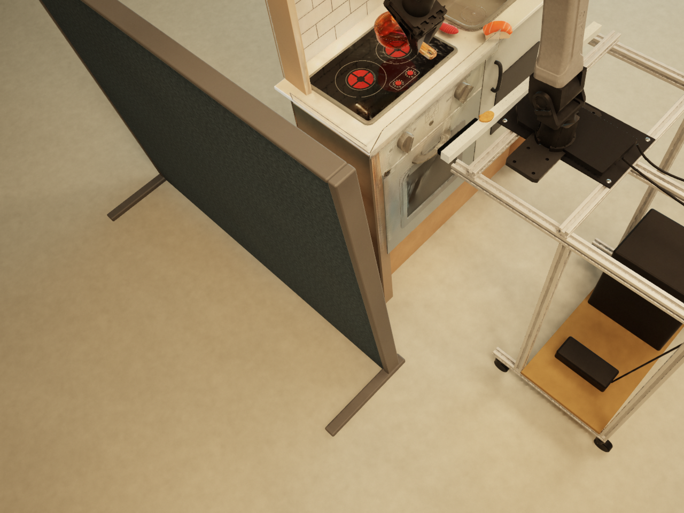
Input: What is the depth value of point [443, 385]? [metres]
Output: 1.66m.
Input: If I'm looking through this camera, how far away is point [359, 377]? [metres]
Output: 1.70m.
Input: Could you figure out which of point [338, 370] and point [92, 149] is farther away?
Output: Point [92, 149].
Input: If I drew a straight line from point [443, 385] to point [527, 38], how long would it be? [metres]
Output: 0.88m.
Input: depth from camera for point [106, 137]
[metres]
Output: 2.25m.
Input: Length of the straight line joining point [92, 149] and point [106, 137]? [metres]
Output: 0.07m.
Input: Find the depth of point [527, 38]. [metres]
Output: 1.45m.
